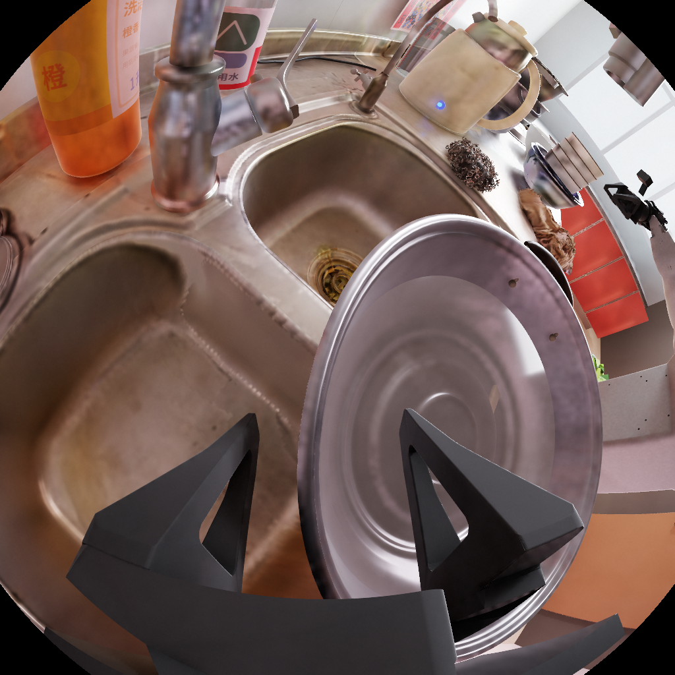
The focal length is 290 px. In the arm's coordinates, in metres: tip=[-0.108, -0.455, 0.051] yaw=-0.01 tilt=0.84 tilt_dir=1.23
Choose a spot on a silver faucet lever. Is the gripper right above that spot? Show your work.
Silver faucet lever: pixel (277, 110)
Going straight down, the gripper lands at: (316, 423)
Error right in the picture ≈ -0.044 m
Error up in the picture ≈ 0.169 m
Picture right, in the arm's axes = (cos(yaw), sin(yaw)) = (cos(-0.01), sin(-0.01)) = (1.000, -0.010)
Picture up, in the arm's axes = (-sin(yaw), cos(yaw)) = (0.010, 1.000)
Move = error right × picture right + error up × picture up = -0.044 × (1.000, -0.010) + 0.169 × (0.010, 1.000) = (-0.042, 0.169) m
Target = tip + move = (-0.108, -0.455) + (-0.042, 0.169) = (-0.150, -0.286) m
Length of the move = √((-0.042)² + 0.169²) = 0.174 m
Lined up (within 0.02 m)? 0.174 ≥ 0.02, so no
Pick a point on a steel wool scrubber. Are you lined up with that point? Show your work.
Steel wool scrubber: pixel (463, 153)
Going straight down, the gripper lands at: (316, 423)
Error right in the picture ≈ 0.205 m
Error up in the picture ≈ 0.341 m
Picture right, in the arm's axes = (cos(yaw), sin(yaw)) = (cos(-0.01), sin(-0.01)) = (1.000, -0.010)
Picture up, in the arm's axes = (-sin(yaw), cos(yaw)) = (0.010, 1.000)
Move = error right × picture right + error up × picture up = 0.205 × (1.000, -0.010) + 0.341 × (0.010, 1.000) = (0.208, 0.339) m
Target = tip + move = (-0.108, -0.455) + (0.208, 0.339) = (0.100, -0.116) m
Length of the move = √(0.208² + 0.339²) = 0.398 m
Lined up (within 0.02 m)? 0.398 ≥ 0.02, so no
